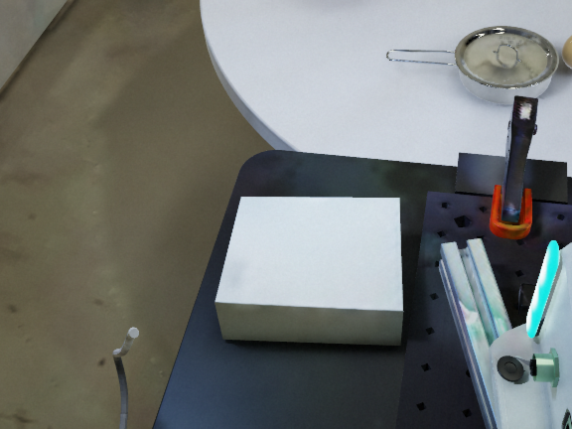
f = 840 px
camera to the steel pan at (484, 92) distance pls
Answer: 31.7 in
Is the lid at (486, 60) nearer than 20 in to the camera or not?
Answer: No
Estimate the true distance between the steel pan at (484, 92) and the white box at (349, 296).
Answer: 15.4 in
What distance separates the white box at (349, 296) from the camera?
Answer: 19.1 in
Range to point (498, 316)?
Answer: 18.5 in
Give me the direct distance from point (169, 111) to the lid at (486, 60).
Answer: 49.5 in
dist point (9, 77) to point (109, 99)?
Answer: 11.4 in
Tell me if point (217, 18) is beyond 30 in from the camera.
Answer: Yes
